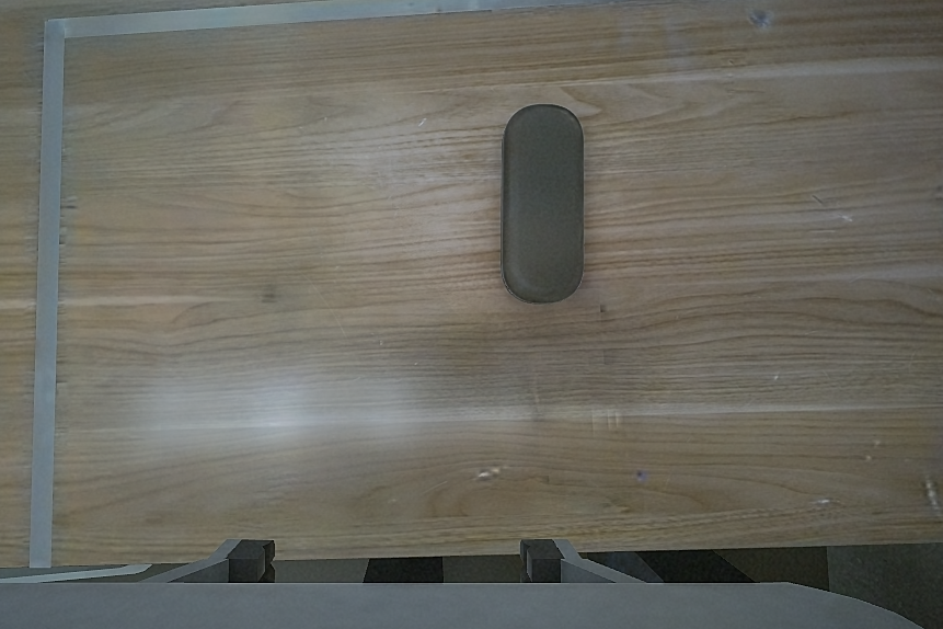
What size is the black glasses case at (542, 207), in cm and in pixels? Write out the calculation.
Real size ≈ 15.7 cm
Edges: (542, 104), (542, 304)
Size in pixels = 304 - 104 = 200 px
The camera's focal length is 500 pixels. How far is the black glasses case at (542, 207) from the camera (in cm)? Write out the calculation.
Distance from the camera = focal length · real size / size in pixels = 500 · 15.7 / 200 = 39.2 cm
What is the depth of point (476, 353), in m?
0.419
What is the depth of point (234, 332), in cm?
42.4
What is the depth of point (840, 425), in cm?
41.0
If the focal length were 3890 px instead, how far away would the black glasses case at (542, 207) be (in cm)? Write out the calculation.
Distance from the camera = focal length · real size / size in pixels = 3890 · 15.7 / 200 = 305.4 cm
